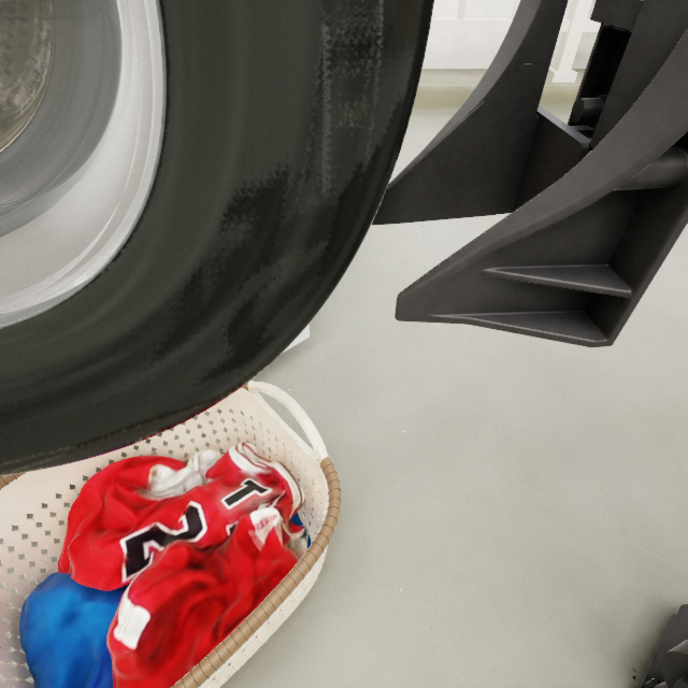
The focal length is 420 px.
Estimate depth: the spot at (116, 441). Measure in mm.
259 millimetres.

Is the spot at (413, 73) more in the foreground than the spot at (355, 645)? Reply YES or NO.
YES.

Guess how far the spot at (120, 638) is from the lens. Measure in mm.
It's about 284 millimetres away.

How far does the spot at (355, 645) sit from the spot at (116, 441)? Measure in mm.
Looks like 296 millimetres.

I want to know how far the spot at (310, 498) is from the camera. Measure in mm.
Roughly 422 millimetres from the viewpoint.

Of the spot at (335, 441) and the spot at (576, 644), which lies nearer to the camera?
The spot at (576, 644), by the look of it.

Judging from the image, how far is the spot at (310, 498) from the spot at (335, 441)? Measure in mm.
128 millimetres or so.

